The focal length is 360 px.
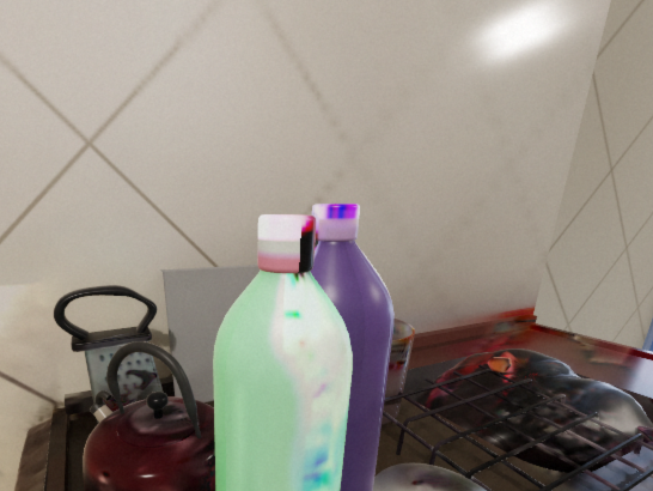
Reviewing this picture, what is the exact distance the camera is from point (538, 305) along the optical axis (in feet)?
4.18

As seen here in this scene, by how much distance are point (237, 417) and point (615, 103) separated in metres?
1.47

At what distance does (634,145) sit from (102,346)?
159.8 centimetres

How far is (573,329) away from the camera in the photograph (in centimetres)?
143.5

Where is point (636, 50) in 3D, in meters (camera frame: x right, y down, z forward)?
(0.773, -0.483, 1.325)

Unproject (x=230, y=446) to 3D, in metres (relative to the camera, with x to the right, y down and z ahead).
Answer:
(-0.048, 0.096, 0.153)

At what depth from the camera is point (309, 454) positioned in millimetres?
152

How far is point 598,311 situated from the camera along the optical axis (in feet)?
4.97

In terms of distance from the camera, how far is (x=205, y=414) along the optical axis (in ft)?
1.27

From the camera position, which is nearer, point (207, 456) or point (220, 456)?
point (220, 456)

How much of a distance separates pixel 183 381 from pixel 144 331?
0.517ft

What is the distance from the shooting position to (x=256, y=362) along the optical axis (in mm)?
146

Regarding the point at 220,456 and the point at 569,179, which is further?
the point at 569,179

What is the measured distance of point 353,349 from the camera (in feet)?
0.82

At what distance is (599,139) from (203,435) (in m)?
1.36

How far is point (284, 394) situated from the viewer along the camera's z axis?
14.6 cm

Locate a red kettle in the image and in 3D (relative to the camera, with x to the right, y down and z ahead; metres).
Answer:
(151, 485), at (-0.169, 0.226, 0.277)

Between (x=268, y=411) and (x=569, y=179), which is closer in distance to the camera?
(x=268, y=411)
